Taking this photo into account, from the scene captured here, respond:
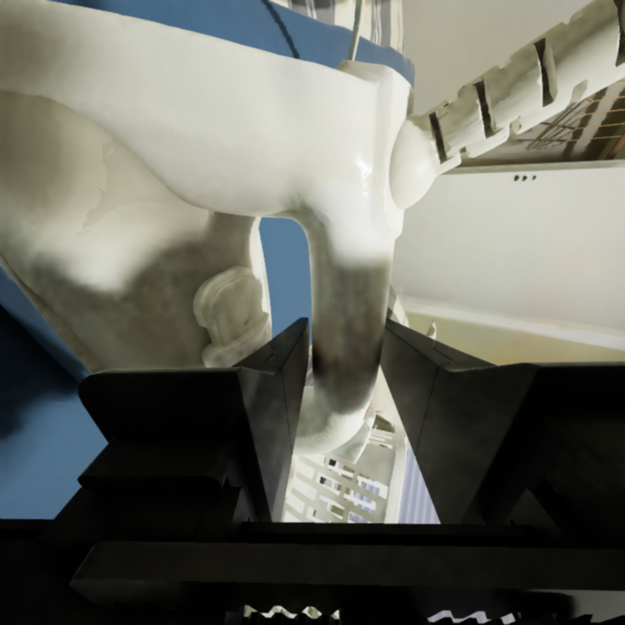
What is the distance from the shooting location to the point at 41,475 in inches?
3.93

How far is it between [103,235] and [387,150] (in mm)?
75

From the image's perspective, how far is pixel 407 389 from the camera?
74mm

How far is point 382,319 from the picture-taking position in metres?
0.07

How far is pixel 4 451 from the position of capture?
0.290 ft

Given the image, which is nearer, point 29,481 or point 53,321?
point 53,321

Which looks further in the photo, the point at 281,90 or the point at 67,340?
the point at 67,340

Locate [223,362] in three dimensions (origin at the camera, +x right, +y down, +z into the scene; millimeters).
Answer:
(-44, 25, 110)

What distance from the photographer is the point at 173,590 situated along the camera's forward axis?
2.5 centimetres

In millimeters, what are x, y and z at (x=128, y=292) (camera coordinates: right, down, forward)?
(-67, -7, 80)

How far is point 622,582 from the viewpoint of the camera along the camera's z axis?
2.2 cm

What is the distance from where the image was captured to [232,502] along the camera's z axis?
36 millimetres

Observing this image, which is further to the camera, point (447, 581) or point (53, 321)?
point (53, 321)

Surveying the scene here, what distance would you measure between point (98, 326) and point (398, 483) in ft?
1.71

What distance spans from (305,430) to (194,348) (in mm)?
68

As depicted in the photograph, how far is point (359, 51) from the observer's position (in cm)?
29.3

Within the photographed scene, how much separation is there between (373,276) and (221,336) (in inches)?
3.04
